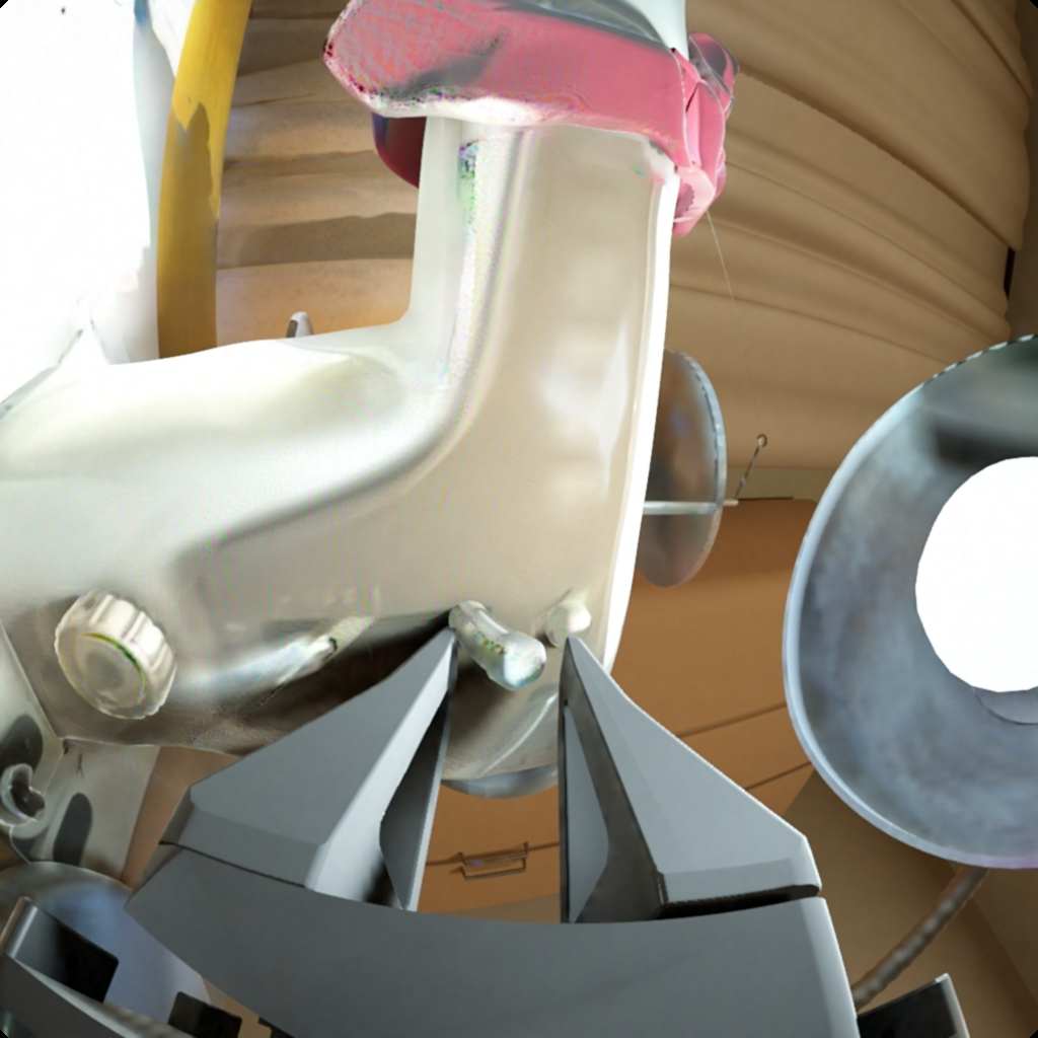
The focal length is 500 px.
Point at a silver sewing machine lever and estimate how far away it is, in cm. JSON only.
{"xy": [495, 652], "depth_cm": 9.7}
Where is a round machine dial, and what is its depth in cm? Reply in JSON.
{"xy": [99, 643], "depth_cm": 8.0}
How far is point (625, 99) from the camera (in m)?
0.08
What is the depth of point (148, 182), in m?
0.14
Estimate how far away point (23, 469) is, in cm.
7.7
